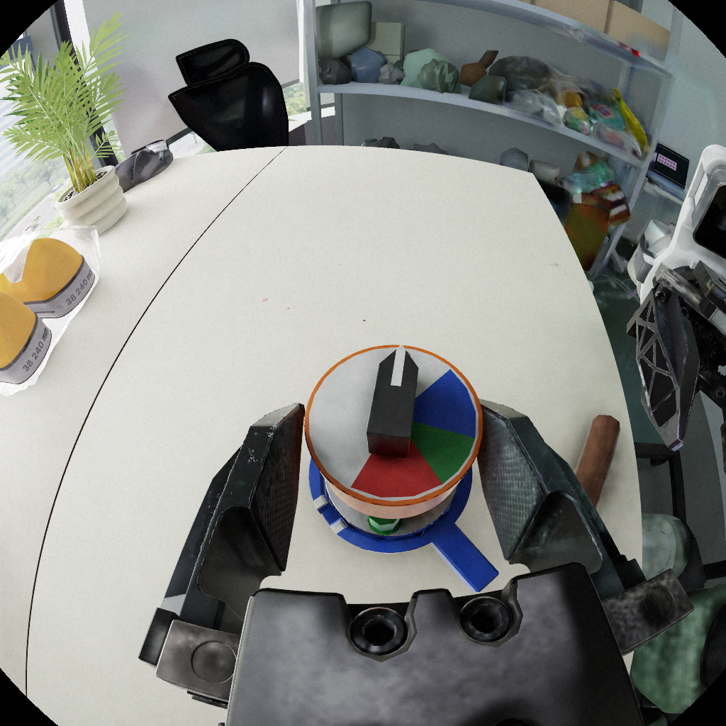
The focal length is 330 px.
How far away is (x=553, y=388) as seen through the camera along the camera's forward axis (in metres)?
0.197

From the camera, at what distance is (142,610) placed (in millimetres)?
117

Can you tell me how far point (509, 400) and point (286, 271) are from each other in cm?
19.7

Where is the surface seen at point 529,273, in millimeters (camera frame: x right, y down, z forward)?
(150, -81, 262)

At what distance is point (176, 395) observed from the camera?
0.195m

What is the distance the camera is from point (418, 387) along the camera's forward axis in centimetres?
9.3

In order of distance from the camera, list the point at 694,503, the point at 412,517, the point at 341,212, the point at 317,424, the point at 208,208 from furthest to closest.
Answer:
1. the point at 694,503
2. the point at 208,208
3. the point at 341,212
4. the point at 412,517
5. the point at 317,424

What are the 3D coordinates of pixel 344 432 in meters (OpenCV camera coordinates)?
(-0.005, 0.019, 0.086)

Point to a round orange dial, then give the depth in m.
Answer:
[383, 408], 0.074 m

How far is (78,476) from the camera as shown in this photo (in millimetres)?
157

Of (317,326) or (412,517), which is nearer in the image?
(412,517)

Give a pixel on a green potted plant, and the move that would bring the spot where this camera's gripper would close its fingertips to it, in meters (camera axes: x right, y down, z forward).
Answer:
(86, 204), offset (-0.370, -0.221, 0.178)

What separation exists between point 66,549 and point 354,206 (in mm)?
394

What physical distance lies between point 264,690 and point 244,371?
7.99 inches

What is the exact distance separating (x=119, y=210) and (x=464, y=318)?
1.535ft

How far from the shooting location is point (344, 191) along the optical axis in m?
0.339

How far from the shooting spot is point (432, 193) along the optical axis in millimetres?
338

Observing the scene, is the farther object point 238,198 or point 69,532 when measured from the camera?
point 238,198

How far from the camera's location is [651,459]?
2.830ft
